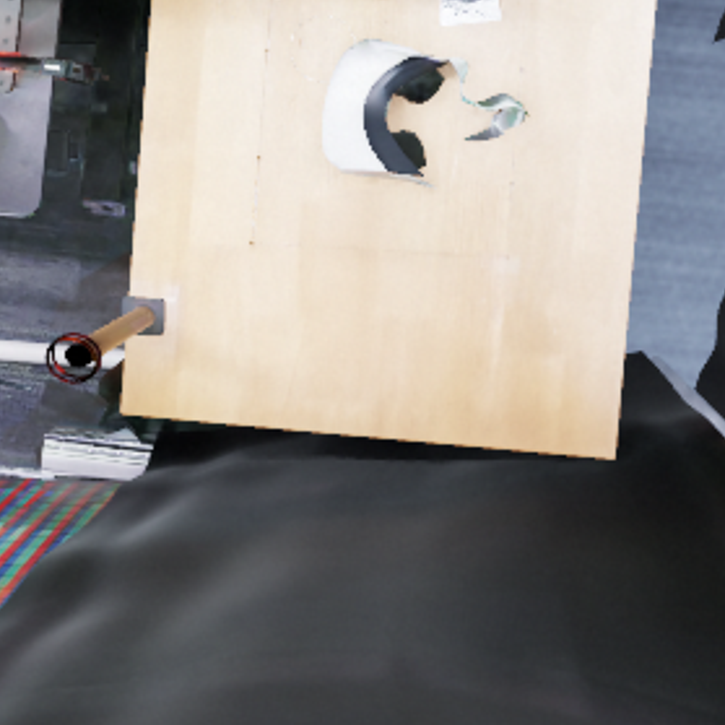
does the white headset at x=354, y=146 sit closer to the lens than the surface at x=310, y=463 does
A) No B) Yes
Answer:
B
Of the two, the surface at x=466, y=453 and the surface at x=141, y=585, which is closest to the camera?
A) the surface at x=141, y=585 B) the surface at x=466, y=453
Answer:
A
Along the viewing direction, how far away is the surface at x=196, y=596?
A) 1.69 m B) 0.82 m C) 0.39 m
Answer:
A
